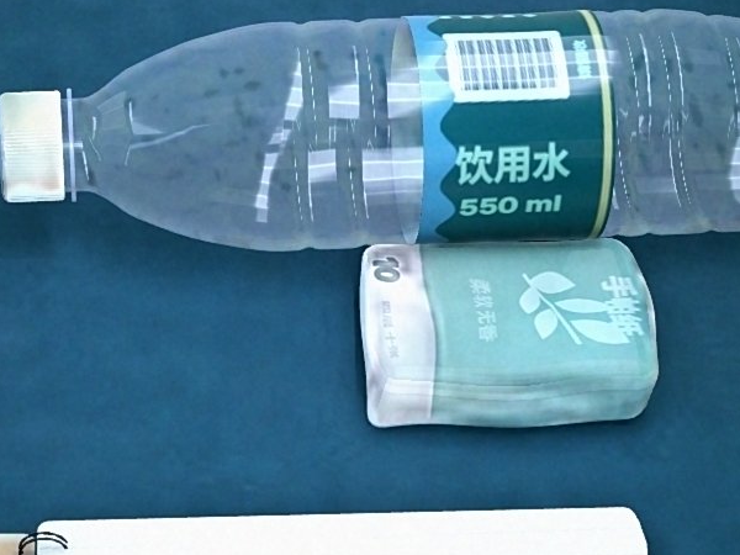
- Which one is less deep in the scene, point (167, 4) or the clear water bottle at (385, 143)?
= clear water bottle at (385, 143)
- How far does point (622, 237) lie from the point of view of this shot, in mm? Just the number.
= 704
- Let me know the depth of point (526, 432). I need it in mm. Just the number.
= 649
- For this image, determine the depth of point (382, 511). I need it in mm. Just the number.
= 628
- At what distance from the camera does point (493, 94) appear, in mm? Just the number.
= 653
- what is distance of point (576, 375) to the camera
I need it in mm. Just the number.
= 641
